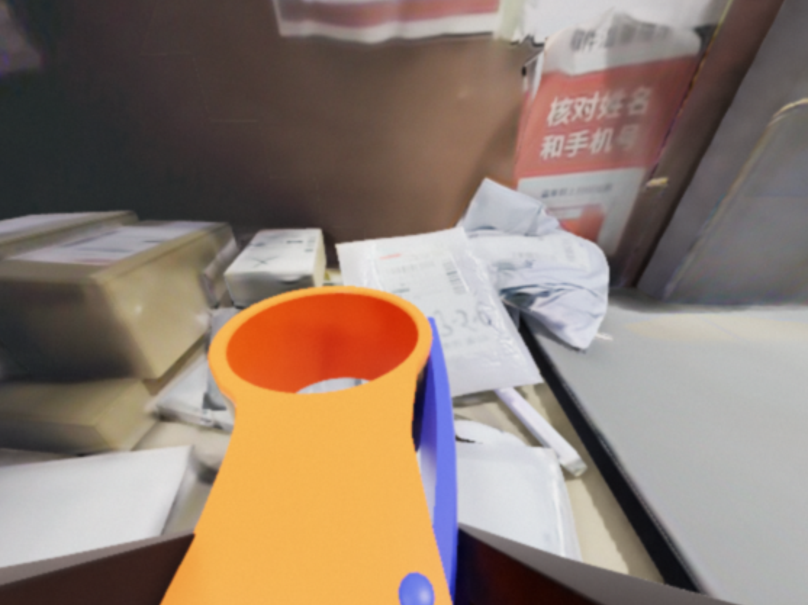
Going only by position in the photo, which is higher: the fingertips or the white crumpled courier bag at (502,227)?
the white crumpled courier bag at (502,227)
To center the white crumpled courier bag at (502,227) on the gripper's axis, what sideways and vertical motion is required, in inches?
right: 6.0 inches and up: 8.0 inches
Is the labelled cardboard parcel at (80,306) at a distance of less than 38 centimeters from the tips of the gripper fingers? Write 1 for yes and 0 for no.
1
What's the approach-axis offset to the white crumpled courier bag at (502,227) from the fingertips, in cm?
26.1 centimeters
